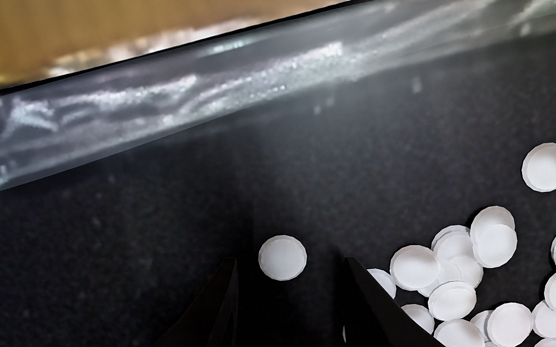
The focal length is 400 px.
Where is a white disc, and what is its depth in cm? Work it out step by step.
Position in the image: (273, 256)
Edges: (258, 255), (306, 260)
Size in pixels = √((306 − 258)² + (260 − 255)²) = 48 px
Real size ≈ 1.6 cm
Distance = focal length × real size / size in pixels = 400 × 1.6 / 48 = 13.3 cm
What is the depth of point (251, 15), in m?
0.11
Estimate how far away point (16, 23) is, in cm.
10.8
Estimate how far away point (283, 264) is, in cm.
13.0
